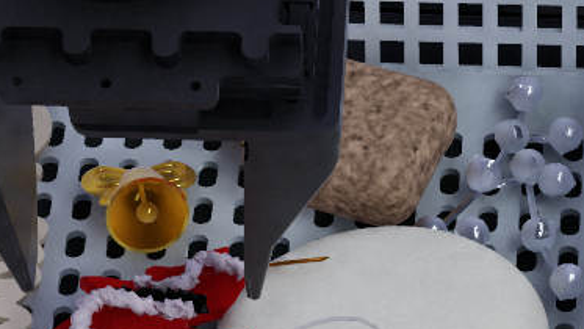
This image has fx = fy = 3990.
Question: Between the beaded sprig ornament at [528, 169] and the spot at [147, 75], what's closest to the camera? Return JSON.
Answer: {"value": "spot at [147, 75]"}

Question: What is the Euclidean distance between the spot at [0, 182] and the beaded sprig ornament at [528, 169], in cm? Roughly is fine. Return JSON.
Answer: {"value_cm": 16}

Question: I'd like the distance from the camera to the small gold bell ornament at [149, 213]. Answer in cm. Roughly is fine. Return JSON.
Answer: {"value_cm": 101}

